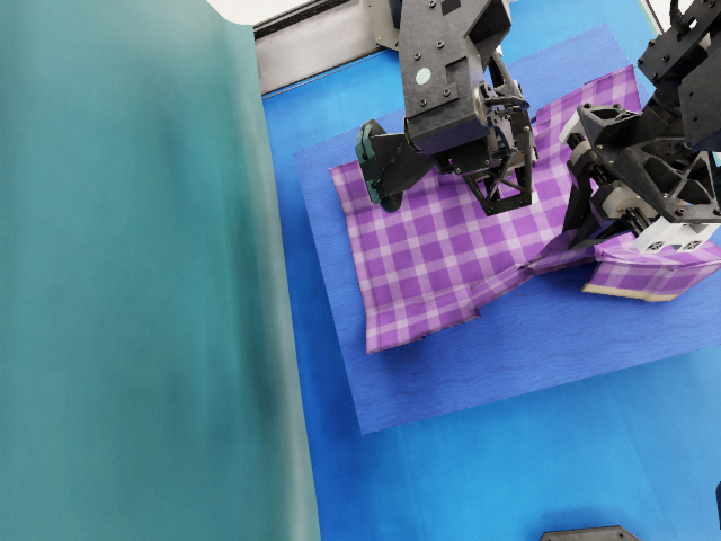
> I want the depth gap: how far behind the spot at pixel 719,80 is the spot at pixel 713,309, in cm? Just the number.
22.2
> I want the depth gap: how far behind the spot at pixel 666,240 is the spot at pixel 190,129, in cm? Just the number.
30.7
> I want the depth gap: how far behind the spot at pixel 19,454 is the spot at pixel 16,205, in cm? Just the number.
4.1
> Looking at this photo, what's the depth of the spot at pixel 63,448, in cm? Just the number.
29.8
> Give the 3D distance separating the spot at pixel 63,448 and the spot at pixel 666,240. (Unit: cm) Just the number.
48.5
